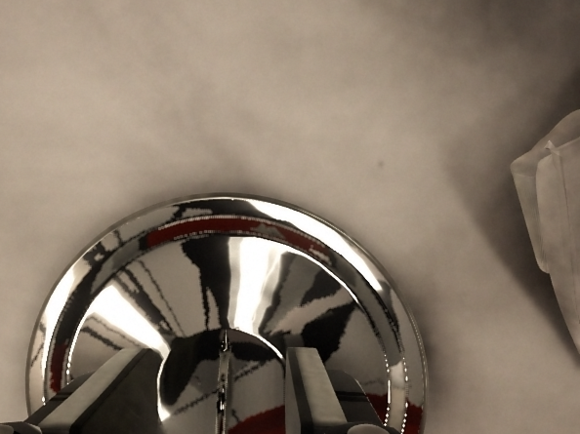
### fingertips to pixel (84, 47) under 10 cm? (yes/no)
Yes.

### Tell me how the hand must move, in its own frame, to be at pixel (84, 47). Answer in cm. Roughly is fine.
Left: 3 cm; up: 8 cm; forward: 1 cm.

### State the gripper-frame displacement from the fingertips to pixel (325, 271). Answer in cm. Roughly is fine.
Right: 2 cm; up: 3 cm; forward: 1 cm.

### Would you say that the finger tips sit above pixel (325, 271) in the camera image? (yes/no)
No.

